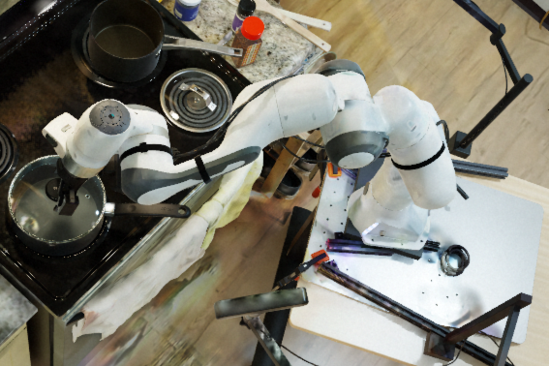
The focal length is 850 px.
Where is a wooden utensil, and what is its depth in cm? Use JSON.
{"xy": [309, 22], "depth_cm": 229.9}
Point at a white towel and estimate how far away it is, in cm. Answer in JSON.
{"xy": [125, 301], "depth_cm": 198.8}
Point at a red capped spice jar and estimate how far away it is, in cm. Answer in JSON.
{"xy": [252, 46], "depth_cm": 212.6}
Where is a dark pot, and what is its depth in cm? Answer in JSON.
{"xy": [129, 31], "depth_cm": 210.2}
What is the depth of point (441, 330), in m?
2.138
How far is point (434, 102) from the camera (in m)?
3.352
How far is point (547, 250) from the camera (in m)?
2.318
